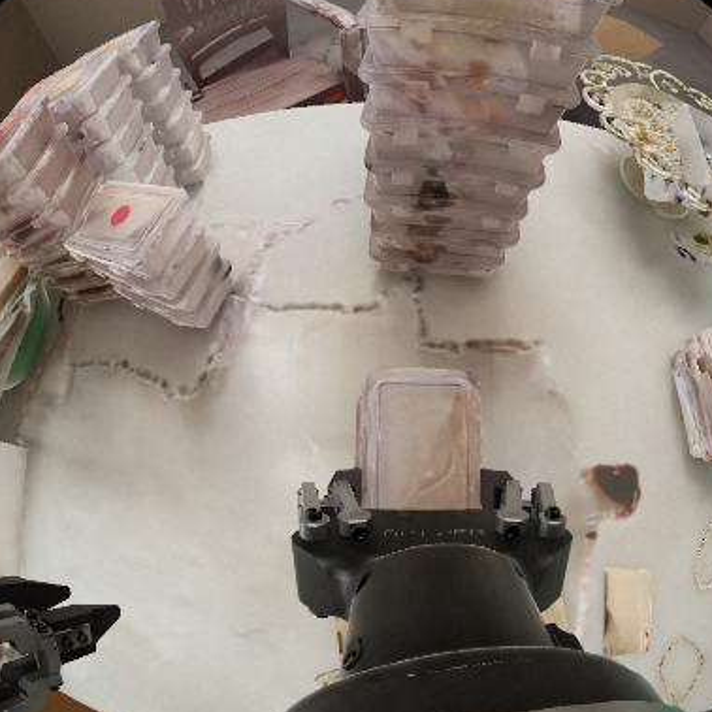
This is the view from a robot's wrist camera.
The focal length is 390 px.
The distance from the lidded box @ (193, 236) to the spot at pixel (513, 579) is 0.28 metres.
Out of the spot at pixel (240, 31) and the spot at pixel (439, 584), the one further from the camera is the spot at pixel (240, 31).
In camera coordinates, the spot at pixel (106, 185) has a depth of 0.26 metres.
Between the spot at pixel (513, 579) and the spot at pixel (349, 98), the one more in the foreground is the spot at pixel (513, 579).
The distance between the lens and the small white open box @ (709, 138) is 0.25 metres.
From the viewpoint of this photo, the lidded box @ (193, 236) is 0.26 metres away.
